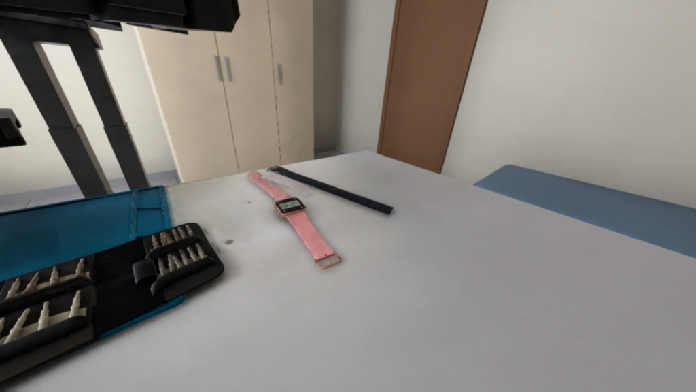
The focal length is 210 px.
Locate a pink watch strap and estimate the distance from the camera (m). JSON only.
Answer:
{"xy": [273, 188], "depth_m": 0.343}

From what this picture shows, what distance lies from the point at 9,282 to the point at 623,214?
1967 mm

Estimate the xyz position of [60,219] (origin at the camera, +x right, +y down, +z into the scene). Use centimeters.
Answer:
(-32.7, 2.7, 24.4)

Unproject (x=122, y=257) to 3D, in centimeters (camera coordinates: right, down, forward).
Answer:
(-20.7, 5.6, 19.6)

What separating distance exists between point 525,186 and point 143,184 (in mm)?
1966

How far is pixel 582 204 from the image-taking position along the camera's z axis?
47.76 inches

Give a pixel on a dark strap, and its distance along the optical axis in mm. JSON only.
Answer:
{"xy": [349, 194], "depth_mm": 344}

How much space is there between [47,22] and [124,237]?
63.6cm

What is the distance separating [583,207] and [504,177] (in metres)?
0.454

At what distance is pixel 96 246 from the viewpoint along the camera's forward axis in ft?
0.691

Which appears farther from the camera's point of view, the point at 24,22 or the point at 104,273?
the point at 24,22

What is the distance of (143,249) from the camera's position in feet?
0.675

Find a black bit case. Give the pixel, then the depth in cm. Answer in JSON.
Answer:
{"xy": [134, 271], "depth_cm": 17.5}

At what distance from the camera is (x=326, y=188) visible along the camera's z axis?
360 millimetres

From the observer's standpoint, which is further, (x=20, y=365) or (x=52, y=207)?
(x=52, y=207)

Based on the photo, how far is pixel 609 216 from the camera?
3.627 feet

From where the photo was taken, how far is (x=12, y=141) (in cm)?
17.6

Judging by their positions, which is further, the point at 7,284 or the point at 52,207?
the point at 52,207

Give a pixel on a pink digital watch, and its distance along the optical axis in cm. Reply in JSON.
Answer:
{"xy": [301, 223], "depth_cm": 26.3}

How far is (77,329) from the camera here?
13.8 centimetres

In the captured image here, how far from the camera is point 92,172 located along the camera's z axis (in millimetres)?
600
